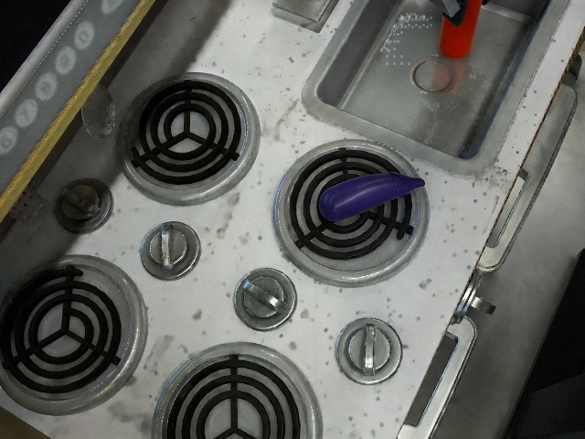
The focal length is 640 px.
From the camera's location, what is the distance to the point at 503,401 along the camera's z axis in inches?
39.98

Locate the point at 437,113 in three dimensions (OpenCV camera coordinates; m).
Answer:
(0.149, -0.108, 0.656)

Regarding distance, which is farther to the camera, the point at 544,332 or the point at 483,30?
the point at 544,332

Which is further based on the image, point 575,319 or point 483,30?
point 575,319

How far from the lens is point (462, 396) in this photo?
1.02 metres

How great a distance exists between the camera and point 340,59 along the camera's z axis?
2.039 ft

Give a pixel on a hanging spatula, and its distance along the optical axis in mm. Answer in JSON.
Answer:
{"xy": [14, 214], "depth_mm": 486}

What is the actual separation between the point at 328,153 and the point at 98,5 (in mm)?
283

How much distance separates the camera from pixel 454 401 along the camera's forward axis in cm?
102.3

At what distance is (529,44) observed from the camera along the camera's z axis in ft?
1.95

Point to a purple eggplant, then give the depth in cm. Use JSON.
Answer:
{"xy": [359, 189], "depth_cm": 51.1}

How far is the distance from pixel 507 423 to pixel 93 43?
87.4cm

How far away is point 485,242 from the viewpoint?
0.54 metres

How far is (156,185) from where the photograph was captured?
1.881ft

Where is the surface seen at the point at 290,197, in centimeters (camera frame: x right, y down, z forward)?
(-0.2, -2.0, 55.9)

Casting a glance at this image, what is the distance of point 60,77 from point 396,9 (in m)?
0.48

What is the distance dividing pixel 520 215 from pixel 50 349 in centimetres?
47.6

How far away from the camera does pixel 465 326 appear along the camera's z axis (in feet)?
2.09

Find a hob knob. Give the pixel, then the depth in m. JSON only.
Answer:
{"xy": [169, 256], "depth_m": 0.538}
